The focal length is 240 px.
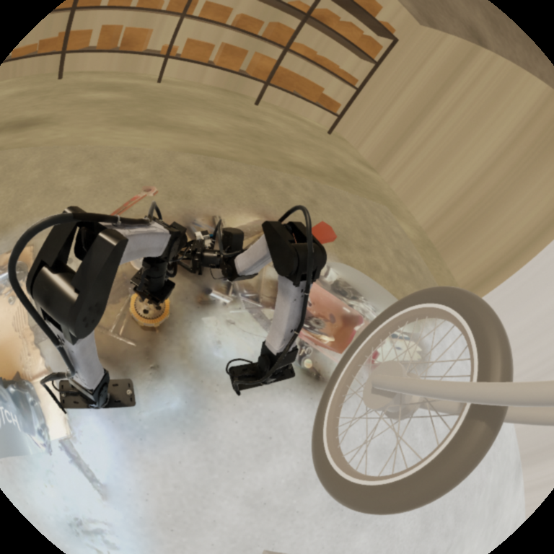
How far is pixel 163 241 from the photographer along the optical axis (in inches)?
14.96

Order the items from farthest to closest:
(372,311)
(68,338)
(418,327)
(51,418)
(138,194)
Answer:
(418,327) → (372,311) → (138,194) → (51,418) → (68,338)

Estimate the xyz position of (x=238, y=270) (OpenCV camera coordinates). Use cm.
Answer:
(-10.1, -1.8, 62.2)

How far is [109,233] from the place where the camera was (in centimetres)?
20.6

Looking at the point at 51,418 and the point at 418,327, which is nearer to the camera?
the point at 51,418

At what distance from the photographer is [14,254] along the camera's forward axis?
0.386 feet

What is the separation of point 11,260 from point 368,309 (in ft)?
3.648

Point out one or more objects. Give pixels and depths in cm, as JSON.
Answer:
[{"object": "yellow friction plate", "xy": [132, 309], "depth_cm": 56.9}]

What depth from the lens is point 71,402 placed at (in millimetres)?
356

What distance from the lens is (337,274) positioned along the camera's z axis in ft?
3.401

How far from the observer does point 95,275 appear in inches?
7.53

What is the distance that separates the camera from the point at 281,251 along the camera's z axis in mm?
447

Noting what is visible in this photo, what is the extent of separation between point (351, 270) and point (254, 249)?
679 millimetres

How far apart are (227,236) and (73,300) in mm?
511

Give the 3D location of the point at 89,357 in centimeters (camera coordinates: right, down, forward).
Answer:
(-28.5, 12.2, 27.2)

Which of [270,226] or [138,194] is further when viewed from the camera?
[138,194]

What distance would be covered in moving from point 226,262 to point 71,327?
49.7 cm

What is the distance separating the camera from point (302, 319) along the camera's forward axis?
0.508m
